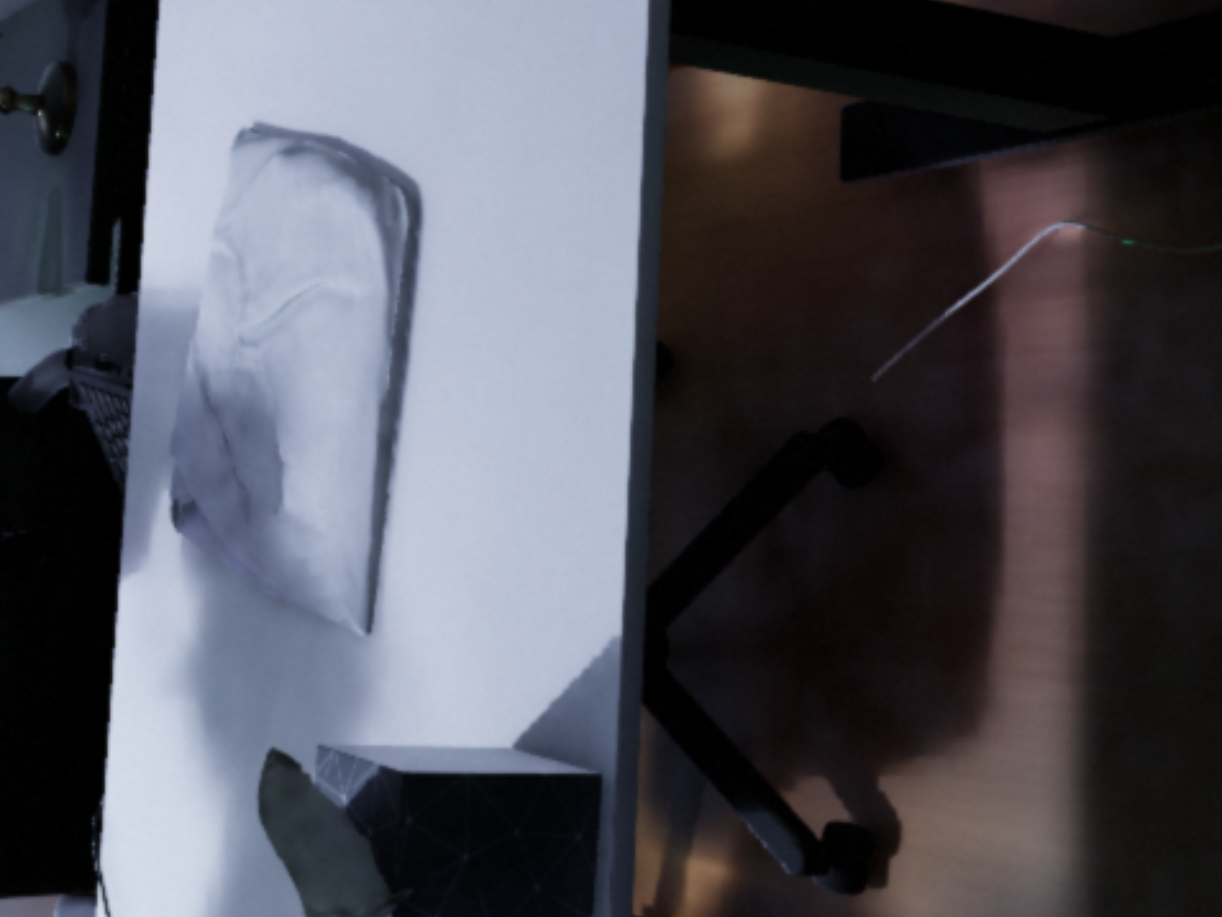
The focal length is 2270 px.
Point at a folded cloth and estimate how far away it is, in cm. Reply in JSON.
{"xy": [331, 357], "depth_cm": 155.2}
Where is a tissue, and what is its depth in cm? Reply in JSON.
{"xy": [329, 867], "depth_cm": 114.8}
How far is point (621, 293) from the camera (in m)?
1.276
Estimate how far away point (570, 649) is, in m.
1.285
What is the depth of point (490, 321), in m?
1.406
